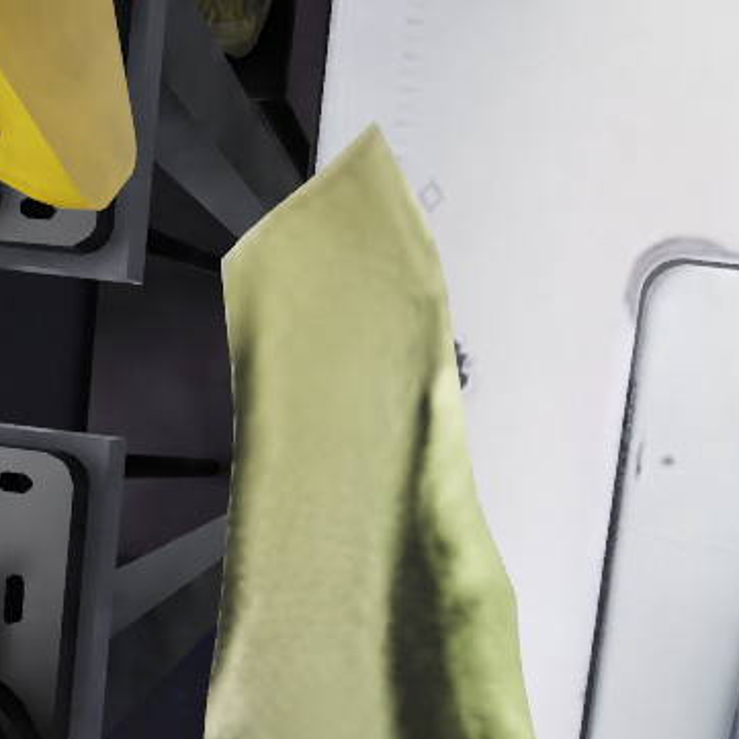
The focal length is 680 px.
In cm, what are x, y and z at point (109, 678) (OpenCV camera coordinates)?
(-10.4, 12.5, 26.7)

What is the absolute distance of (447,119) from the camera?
0.228 m

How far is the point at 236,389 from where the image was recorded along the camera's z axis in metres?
0.101

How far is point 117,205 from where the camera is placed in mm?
217

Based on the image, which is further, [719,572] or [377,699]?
[719,572]

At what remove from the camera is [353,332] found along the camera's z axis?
101 millimetres

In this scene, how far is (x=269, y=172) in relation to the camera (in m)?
0.449

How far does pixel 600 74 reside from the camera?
0.737 feet

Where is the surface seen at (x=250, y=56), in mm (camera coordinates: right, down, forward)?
(-86, -228, 547)

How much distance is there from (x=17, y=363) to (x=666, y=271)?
52.5 centimetres

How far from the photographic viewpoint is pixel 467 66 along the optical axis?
0.749 feet

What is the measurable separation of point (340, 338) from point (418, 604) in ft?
0.136

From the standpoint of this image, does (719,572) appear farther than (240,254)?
Yes

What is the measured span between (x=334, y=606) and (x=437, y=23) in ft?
0.641

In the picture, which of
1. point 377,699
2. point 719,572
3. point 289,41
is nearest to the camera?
point 377,699

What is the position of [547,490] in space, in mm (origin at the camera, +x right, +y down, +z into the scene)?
(59, 40, 217)

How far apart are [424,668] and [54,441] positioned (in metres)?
0.158

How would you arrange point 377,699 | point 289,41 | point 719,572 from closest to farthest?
point 377,699 < point 719,572 < point 289,41

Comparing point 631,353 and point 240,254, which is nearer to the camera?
point 240,254

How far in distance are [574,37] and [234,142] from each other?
7.83 inches

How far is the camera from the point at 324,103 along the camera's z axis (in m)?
0.231

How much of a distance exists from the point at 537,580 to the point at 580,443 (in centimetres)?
4.7

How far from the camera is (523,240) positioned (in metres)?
0.223
